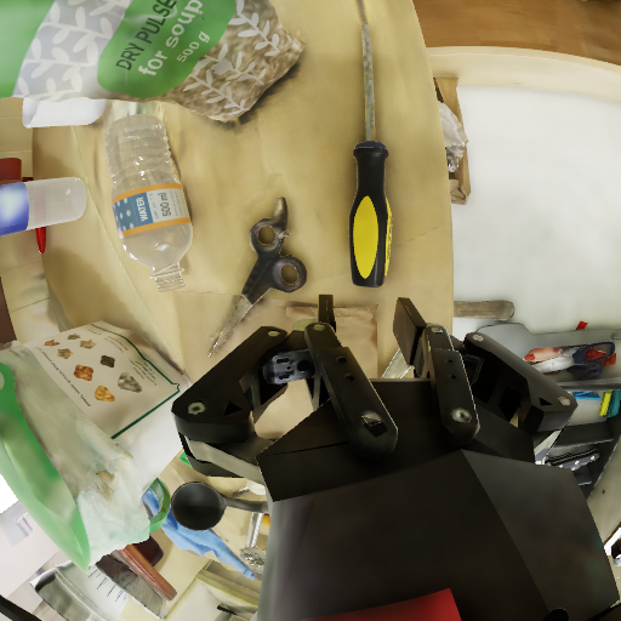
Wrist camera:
The point at (462, 400) is at a depth of 3 in.
The distance between the lens and the wooden spatula located at (507, 312) is 14 in.
The camera is separated from the scissors located at (261, 284) by 10 in.
The camera is separated from the clear plastic bottle located at (157, 221) by 9 in.
When the black ladle located at (200, 496) and the point at (600, 324) are compared by distance to the camera, the closer is the point at (600, 324).
The depth of the point at (118, 423) is 9 in.
The distance between the lens and the point at (56, 392) is 8 in.
